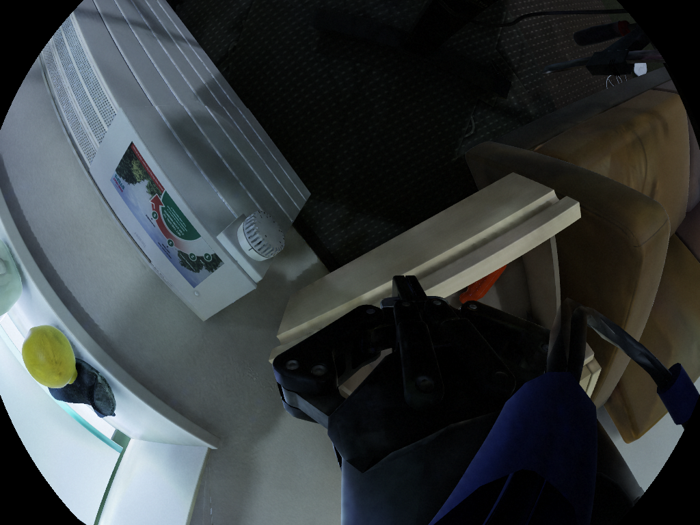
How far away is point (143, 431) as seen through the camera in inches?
10.65

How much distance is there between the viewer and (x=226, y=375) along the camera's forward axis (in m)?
0.332

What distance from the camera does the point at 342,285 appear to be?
0.329 meters

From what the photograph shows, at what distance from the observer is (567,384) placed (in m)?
0.015

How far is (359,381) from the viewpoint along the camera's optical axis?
0.382m

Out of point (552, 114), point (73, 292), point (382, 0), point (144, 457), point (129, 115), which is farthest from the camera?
point (552, 114)

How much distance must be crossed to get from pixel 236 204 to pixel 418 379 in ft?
1.167

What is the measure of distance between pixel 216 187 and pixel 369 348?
315 mm

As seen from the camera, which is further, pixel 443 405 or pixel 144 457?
pixel 144 457

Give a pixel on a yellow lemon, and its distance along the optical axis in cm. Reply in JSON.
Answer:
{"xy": [71, 349], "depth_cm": 14.8}

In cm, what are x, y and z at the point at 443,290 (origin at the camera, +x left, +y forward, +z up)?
(-8.7, 22.7, -2.6)

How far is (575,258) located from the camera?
34.0 cm

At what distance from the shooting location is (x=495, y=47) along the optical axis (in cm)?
55.0

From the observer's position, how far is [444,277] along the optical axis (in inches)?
8.93

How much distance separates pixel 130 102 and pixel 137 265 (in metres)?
0.227

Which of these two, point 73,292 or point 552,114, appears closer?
point 73,292

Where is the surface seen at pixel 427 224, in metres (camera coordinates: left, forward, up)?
(-0.101, 0.324, 0.050)

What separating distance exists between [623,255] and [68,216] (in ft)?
2.402
